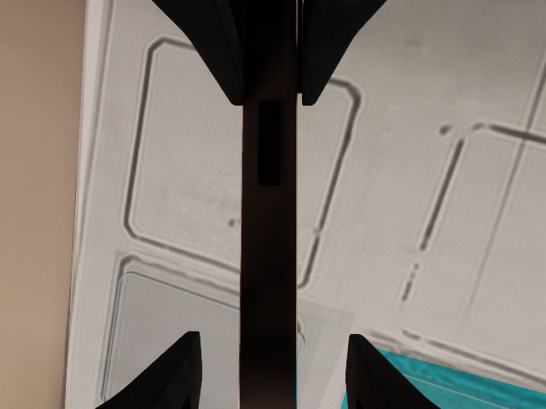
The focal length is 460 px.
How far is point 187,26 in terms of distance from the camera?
8.5cm

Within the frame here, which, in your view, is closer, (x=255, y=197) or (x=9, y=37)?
(x=255, y=197)

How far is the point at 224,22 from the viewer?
0.284ft

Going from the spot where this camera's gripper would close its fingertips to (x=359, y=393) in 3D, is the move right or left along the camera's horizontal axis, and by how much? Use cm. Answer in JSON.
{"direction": "right", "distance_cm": 1.8}

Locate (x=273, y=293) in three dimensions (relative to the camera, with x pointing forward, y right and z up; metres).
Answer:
(0.114, 0.000, -0.022)

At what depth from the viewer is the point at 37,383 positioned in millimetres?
329

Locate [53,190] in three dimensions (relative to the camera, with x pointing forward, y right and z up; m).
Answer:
(0.288, -0.137, 0.009)

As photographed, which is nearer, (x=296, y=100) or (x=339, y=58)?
(x=339, y=58)

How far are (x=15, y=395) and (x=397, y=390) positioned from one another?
34.9cm

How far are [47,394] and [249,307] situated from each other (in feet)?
0.940

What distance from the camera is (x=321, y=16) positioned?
8.1 centimetres

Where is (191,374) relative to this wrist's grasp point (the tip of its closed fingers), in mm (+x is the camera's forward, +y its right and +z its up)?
(-13, -18, -1)

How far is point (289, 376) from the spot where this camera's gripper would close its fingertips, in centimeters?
0.7

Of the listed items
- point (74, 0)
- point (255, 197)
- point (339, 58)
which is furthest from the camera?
point (74, 0)

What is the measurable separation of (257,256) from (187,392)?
35 millimetres

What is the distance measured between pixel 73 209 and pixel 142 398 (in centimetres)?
23.7

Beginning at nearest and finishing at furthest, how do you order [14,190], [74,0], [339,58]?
[339,58] → [74,0] → [14,190]

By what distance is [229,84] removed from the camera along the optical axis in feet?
0.352

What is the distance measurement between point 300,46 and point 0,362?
0.332 metres

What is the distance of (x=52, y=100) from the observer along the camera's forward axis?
27.4cm

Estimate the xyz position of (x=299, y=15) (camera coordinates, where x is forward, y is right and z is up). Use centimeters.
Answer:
(12.5, 0.7, 5.1)

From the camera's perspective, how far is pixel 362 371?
0.305 feet

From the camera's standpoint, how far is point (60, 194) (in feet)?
0.944

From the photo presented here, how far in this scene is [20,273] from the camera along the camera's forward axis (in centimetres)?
31.0

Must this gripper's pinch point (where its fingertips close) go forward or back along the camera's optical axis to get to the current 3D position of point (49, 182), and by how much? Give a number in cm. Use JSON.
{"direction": "forward", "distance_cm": 17.4}

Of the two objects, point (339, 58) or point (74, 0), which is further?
point (74, 0)

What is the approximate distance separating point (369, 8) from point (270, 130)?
0.044 m
